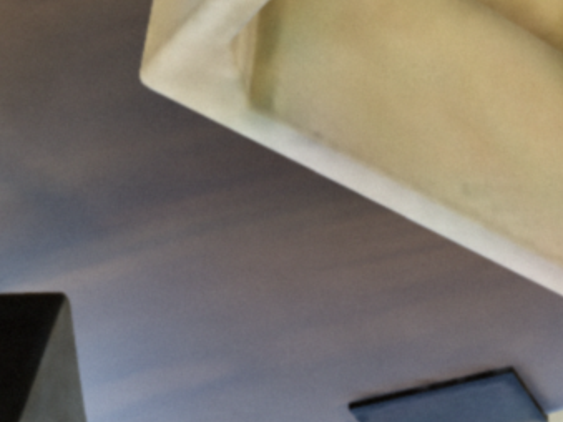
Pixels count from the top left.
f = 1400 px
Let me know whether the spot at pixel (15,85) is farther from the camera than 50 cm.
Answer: no
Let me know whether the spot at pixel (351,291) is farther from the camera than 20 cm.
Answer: yes
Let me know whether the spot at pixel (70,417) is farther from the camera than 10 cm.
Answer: yes
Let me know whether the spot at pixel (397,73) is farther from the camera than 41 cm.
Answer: no
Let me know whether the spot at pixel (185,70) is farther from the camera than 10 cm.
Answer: yes
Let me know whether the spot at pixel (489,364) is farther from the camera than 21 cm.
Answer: yes
